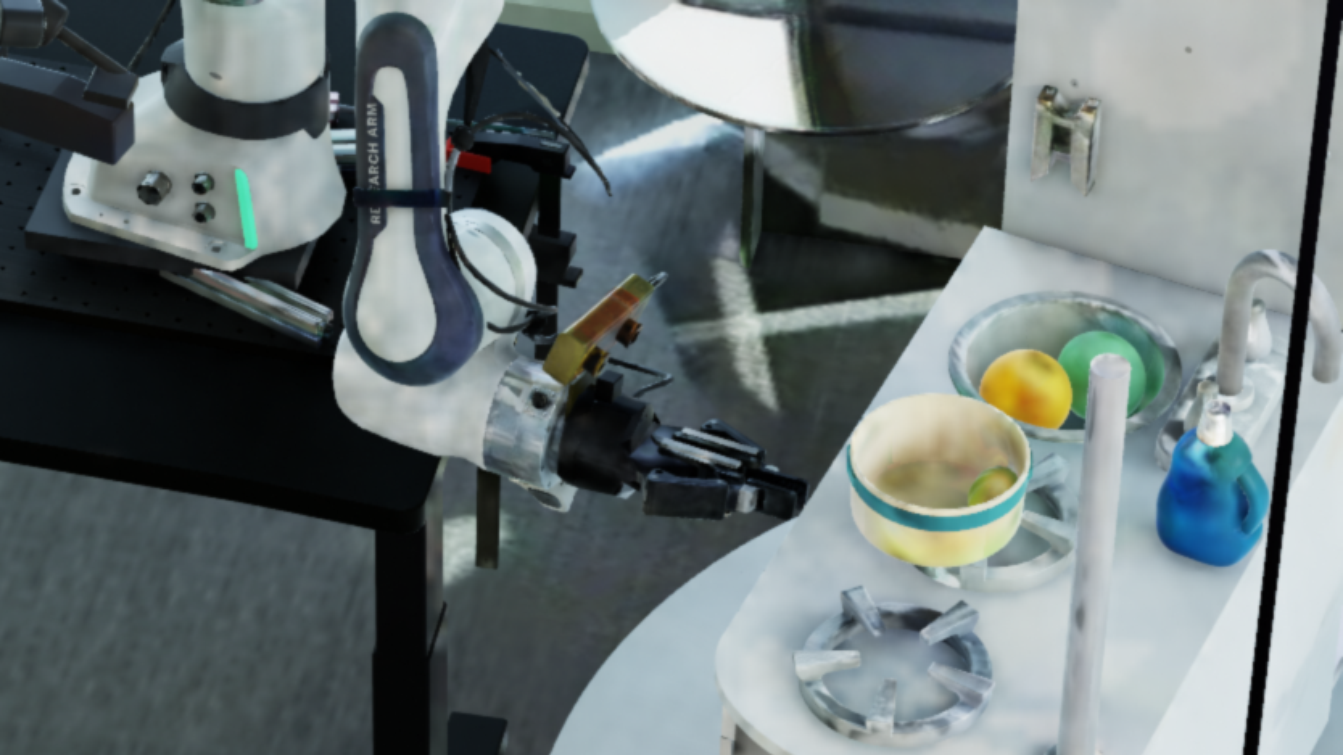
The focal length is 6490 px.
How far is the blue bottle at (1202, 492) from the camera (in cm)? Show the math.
True span ≈ 7.5 cm
Edges: (1162, 482), (1267, 509)
Apparent span = √((1267 − 1162)² + (509 − 482)²) = 108 px
Distance = focal length × true span / apparent span = 6490 × 7.5 / 108 = 450.7 cm
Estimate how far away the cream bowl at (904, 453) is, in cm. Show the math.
True span ≈ 12.2 cm
Edges: (850, 479), (1028, 479)
Apparent span = 1028 − 850 = 178 px
Distance = focal length × true span / apparent span = 6490 × 12.2 / 178 = 444.8 cm
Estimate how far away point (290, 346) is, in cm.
510.4
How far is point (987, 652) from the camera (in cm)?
441.6
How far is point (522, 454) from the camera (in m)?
4.649
